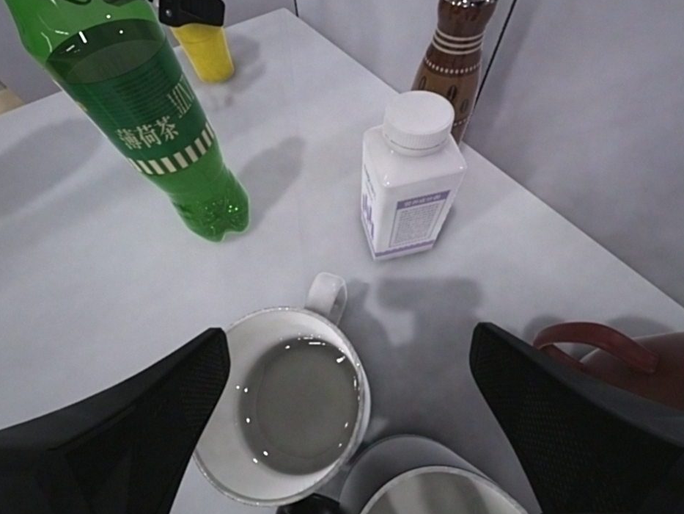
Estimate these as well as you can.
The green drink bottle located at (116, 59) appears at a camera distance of 13.4 cm.
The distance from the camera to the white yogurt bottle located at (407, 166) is 17.4 cm.
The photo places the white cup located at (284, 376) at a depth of 19.4 cm.
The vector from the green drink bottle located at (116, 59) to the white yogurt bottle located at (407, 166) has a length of 15.3 cm.
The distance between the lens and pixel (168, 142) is 17.4 cm.
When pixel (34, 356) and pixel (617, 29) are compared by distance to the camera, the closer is pixel (617, 29).
